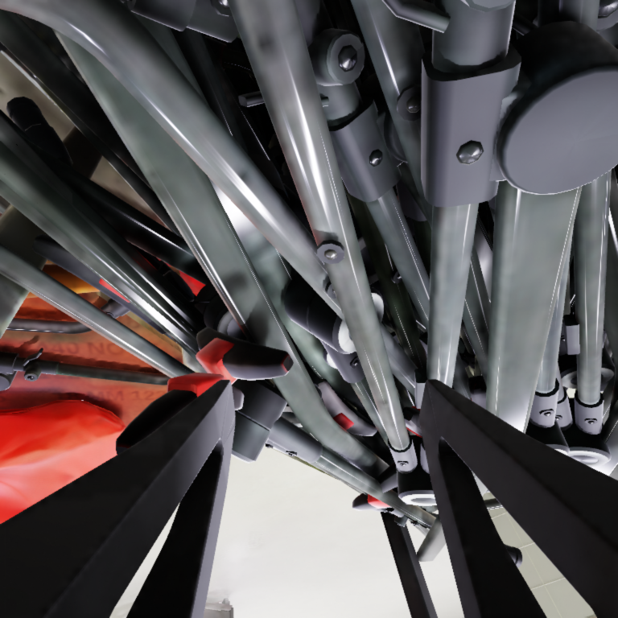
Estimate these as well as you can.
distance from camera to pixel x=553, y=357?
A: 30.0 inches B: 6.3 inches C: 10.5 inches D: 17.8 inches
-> C
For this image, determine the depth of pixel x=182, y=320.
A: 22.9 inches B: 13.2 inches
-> B
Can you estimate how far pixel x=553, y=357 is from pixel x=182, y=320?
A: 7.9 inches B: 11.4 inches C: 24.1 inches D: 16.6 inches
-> B
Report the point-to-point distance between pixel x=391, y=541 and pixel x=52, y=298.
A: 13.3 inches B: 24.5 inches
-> B
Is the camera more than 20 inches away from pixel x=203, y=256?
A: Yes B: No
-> B
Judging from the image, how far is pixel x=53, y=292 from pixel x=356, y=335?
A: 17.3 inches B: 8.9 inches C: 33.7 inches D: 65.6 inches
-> B
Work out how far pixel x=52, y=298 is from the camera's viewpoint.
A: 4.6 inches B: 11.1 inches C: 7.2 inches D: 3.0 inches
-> B
